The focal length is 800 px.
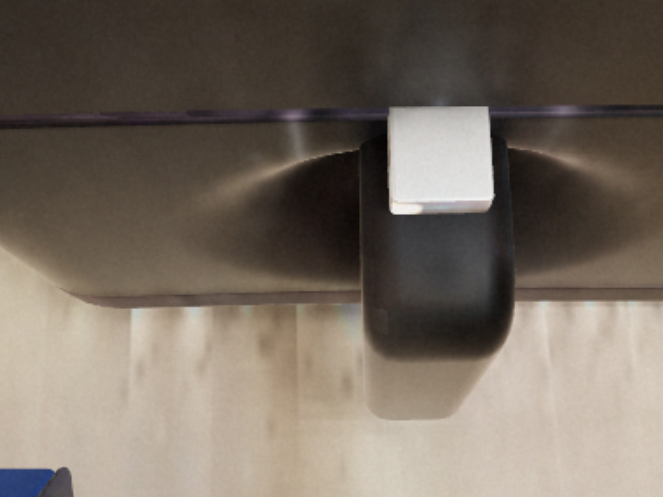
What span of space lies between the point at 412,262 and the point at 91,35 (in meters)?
0.073

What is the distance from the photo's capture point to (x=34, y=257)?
24.8cm

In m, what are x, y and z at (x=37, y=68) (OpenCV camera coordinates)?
(-0.053, -0.032, 0.147)

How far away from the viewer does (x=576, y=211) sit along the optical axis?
0.233 m

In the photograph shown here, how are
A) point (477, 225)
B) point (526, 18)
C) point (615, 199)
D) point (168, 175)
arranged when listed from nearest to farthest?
point (526, 18)
point (477, 225)
point (168, 175)
point (615, 199)

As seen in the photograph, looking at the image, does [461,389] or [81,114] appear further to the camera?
[461,389]

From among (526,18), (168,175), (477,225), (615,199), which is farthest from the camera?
(615,199)

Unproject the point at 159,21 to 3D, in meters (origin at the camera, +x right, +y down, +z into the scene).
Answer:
(-0.028, -0.037, 0.133)

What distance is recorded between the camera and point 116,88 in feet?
0.503

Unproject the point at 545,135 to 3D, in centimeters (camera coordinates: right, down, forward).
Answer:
(4.6, -2.4, 16.9)

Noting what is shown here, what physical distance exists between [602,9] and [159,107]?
85 millimetres

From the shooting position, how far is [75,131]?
6.60 inches

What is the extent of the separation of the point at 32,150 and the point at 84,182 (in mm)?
18

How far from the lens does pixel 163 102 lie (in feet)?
0.519

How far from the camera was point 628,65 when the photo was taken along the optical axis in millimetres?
144

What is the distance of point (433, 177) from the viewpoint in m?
0.158

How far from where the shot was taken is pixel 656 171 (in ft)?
0.612

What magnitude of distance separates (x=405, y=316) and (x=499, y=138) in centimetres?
4.4

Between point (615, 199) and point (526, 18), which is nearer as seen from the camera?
point (526, 18)

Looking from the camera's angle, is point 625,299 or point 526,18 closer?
point 526,18

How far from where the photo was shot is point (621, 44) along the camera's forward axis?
138 millimetres

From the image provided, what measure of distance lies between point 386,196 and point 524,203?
91 mm

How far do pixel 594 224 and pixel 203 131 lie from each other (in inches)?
4.90
